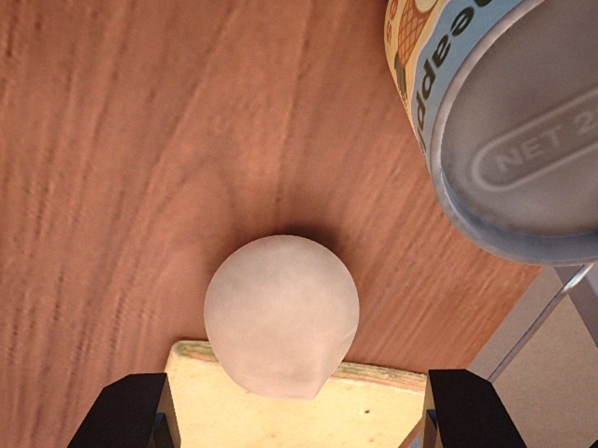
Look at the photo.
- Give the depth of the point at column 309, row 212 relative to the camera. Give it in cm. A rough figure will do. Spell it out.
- Twenty centimetres.
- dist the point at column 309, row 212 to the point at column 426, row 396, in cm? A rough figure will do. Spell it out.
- Eight centimetres.
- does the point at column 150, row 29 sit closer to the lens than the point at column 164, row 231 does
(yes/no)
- Yes.
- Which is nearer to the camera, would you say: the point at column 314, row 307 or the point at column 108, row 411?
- The point at column 108, row 411.
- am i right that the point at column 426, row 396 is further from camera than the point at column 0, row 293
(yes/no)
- No.
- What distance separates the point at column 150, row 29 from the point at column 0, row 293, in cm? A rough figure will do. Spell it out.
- Eleven centimetres.
